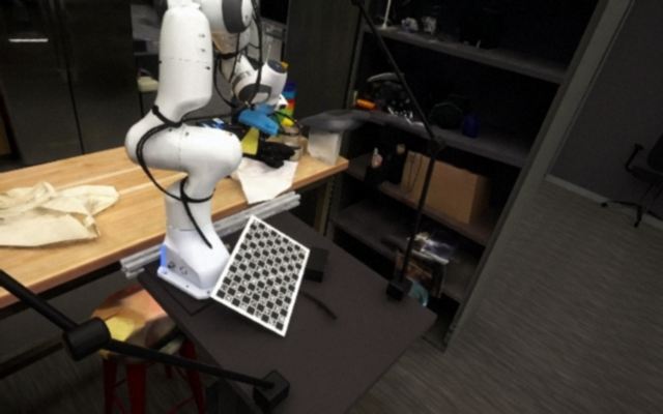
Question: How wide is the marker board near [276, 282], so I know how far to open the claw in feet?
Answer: 0.7 feet

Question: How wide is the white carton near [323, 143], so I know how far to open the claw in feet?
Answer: 0.5 feet

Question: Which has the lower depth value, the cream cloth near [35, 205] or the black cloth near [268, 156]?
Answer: the cream cloth

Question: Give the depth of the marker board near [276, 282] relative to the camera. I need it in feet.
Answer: 3.5 feet

